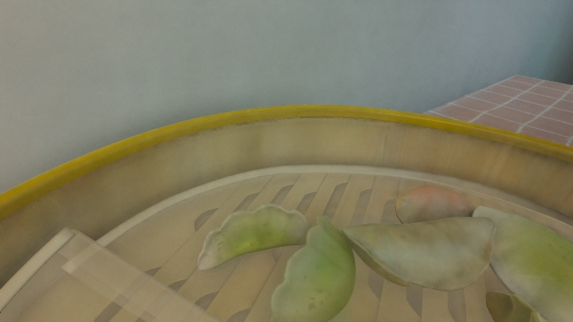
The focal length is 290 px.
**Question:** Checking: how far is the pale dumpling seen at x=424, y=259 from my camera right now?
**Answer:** 0.099 m

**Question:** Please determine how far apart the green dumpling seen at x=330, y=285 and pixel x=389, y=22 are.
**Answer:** 0.219 m

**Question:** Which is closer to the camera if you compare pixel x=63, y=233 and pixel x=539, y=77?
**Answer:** Pixel x=63, y=233

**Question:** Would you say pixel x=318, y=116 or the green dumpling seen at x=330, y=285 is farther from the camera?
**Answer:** Pixel x=318, y=116

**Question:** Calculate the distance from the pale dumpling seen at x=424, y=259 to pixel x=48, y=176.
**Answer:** 0.130 m

